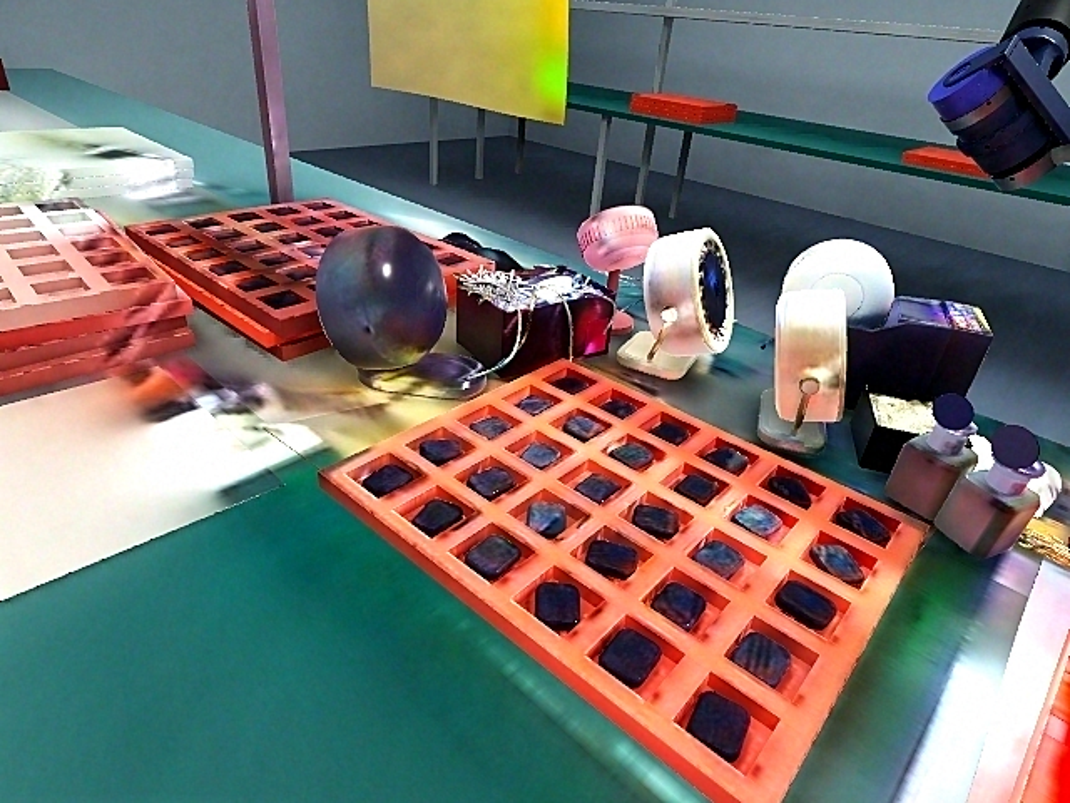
Operator: How far does the white fan at (781,425) sit from the red cell tray at (291,318)?
Robot: Around 583 millimetres.
Operator: Report the point-to-point distance between the full red cell tray at (711,641) and the dark fan at (378,303).
Robot: Approximately 452 millimetres.
Operator: The white fan at (781,425) length?
Robot: Around 176 millimetres, longest side.
Operator: Planning a pinch grasp on the dark fan at (378,303): how wide is it?
Robot: I'd say 140 millimetres.
Operator: Compute the real length of the dark fan at (378,303).
Robot: Roughly 199 millimetres at its longest.
